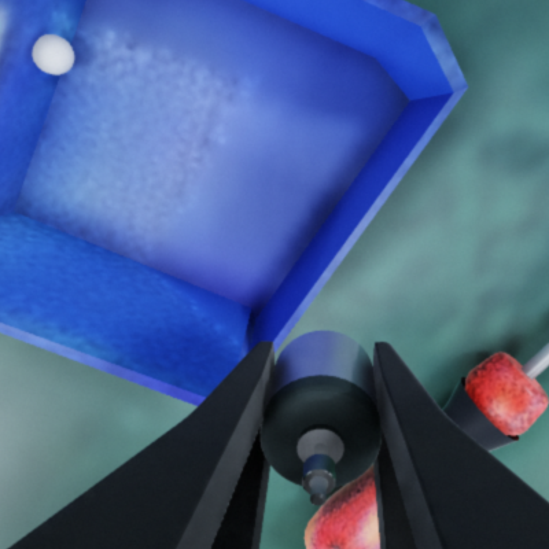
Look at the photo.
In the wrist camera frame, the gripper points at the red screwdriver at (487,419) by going down.
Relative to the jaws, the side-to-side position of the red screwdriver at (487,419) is 5cm to the right.
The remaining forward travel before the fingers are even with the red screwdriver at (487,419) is 4cm.
